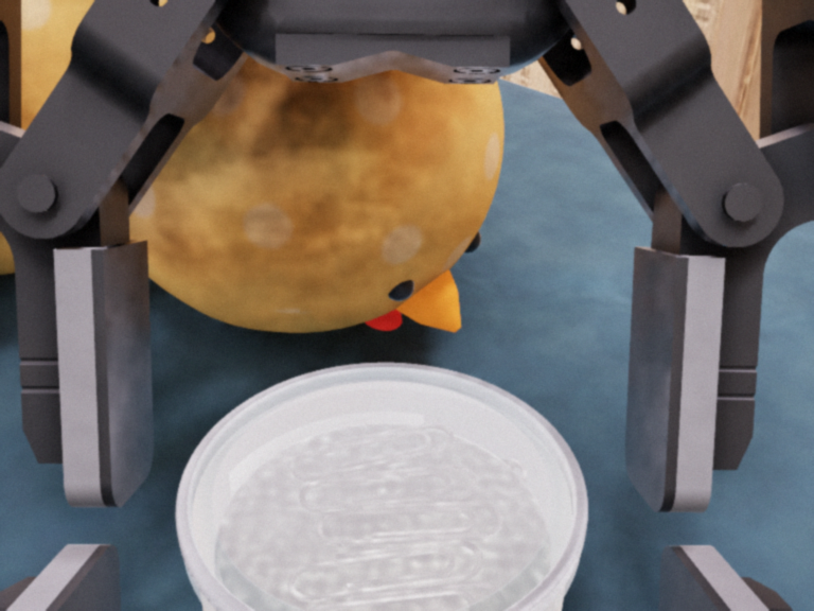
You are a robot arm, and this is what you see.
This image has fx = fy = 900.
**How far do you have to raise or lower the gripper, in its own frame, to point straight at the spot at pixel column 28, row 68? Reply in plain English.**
Nudge it 9.0 cm up.

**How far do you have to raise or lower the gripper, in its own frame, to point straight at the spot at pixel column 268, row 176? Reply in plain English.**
Nudge it 6.7 cm up.

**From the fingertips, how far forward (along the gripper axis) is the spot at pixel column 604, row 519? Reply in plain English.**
Something like 2.9 cm.

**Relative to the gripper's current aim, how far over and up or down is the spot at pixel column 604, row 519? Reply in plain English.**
Move 4.2 cm right and 0.0 cm up.

